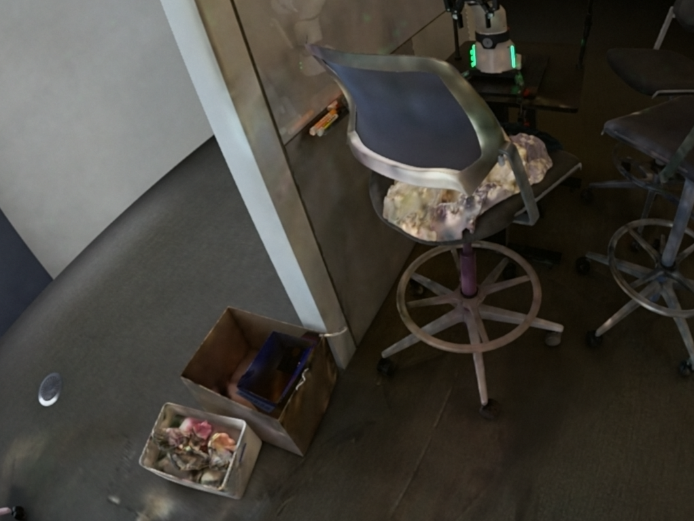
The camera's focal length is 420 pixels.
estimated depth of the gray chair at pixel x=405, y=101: 77 cm
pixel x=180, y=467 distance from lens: 126 cm
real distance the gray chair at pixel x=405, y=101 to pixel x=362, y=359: 110 cm
